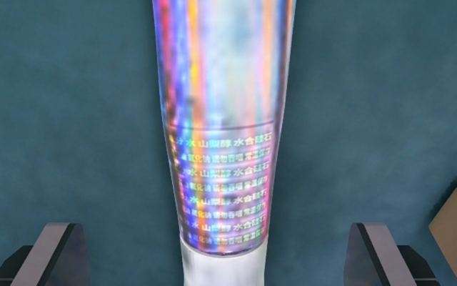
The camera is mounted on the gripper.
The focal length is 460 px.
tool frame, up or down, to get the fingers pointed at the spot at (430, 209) down
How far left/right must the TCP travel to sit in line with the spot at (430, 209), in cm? right by 8.7 cm
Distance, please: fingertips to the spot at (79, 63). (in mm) approx. 90 mm
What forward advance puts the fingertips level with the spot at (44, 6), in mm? approx. 71 mm
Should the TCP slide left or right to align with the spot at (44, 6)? left
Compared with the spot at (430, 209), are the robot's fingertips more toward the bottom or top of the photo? bottom
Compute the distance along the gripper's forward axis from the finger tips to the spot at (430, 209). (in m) approx. 0.070 m
